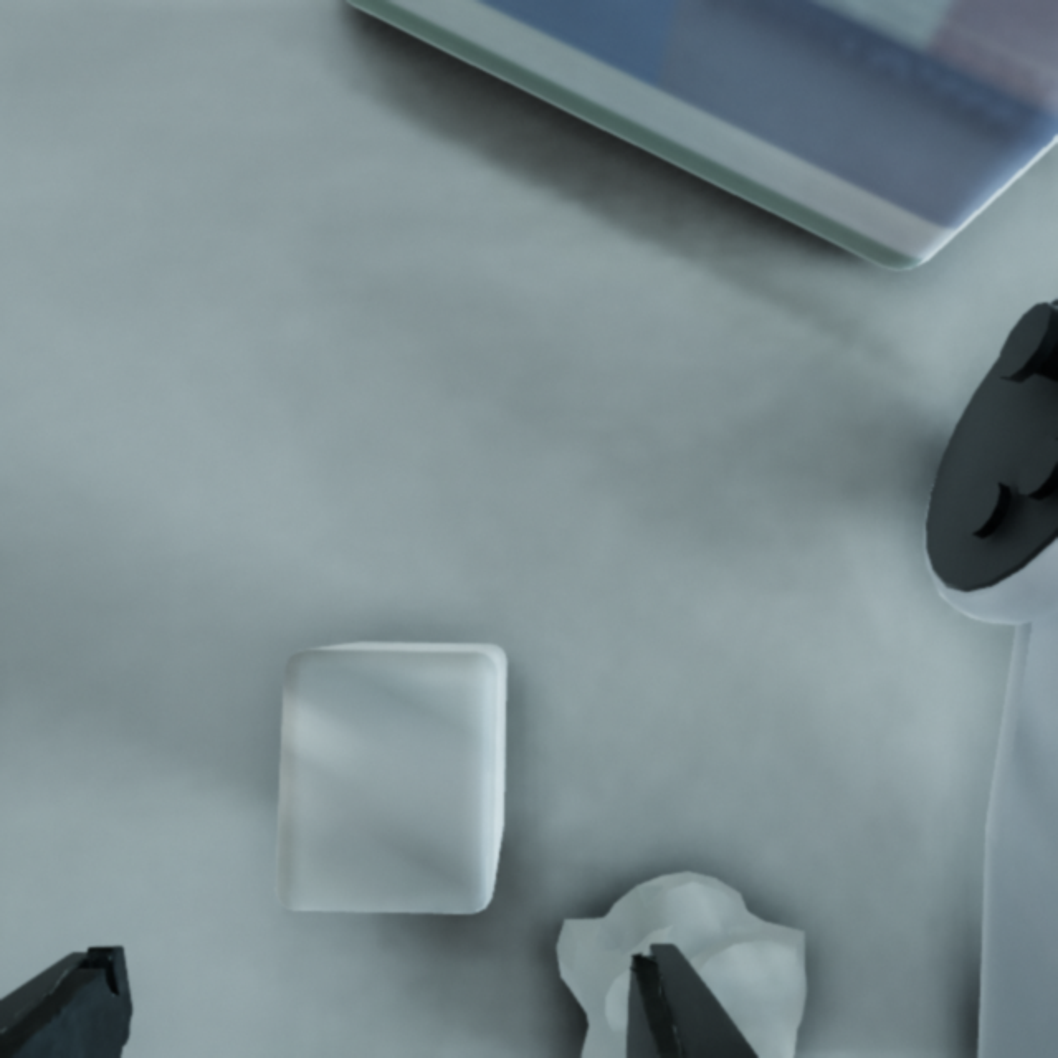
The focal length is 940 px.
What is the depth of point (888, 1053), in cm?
16.5
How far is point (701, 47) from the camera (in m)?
0.140
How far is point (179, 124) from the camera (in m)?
0.183
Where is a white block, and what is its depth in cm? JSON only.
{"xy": [437, 789], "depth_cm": 12.4}
